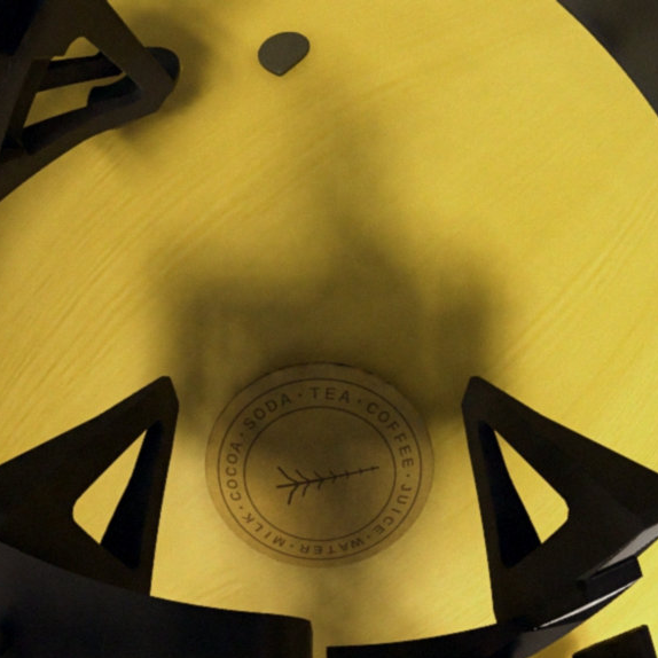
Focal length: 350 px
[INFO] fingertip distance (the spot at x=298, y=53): 15.5 centimeters
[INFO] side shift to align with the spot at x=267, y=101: left 2.4 centimeters
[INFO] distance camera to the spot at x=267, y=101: 13.7 centimeters
